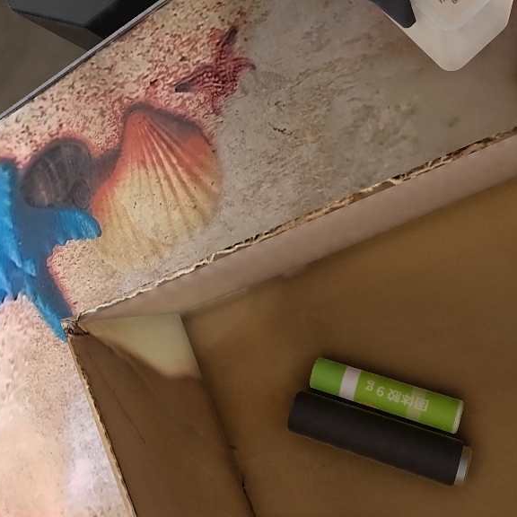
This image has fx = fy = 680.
[INFO] the black cylinder at x=384, y=440 est. width (cm): 2
[INFO] the black cylinder at x=384, y=440 z distance from camera (cm): 30
[INFO] approx. length of the black cylinder at x=384, y=440 (cm): 8
